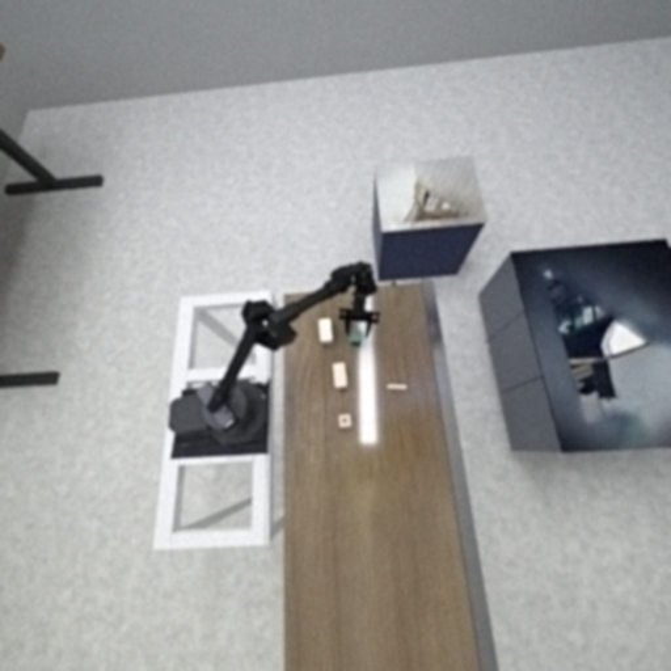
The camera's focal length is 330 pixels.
Depth to the surface at 59,336, please. Tell me briefly. Close to 6.0 feet.
So which is further, the surface at 389,320 or the surface at 654,520? Answer in a sentence. That's the surface at 654,520.
Depth check: which is nearer the camera, the surface at 371,374 or the surface at 299,285? Answer in a sentence. The surface at 371,374 is closest.
depth of the surface at 47,594
Answer in a sentence. The surface at 47,594 sits about 4.6 feet away.
